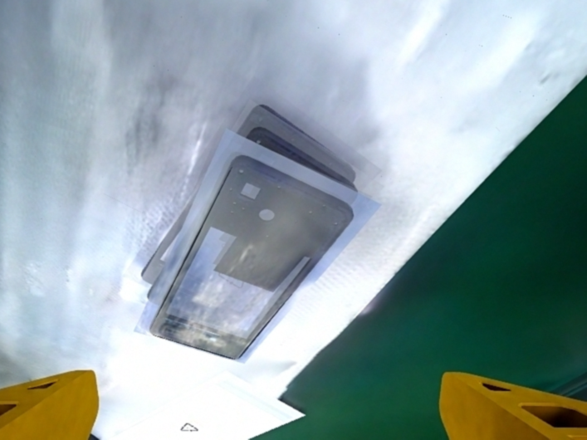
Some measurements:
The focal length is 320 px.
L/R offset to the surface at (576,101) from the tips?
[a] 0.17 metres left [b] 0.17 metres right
[b]
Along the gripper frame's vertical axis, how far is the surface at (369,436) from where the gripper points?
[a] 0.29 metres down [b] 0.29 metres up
[a]
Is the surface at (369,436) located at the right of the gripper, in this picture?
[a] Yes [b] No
[a]
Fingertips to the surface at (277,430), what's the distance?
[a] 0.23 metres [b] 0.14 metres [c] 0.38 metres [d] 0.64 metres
[c]
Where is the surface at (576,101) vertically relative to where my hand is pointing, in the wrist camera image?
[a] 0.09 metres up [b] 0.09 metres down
[a]
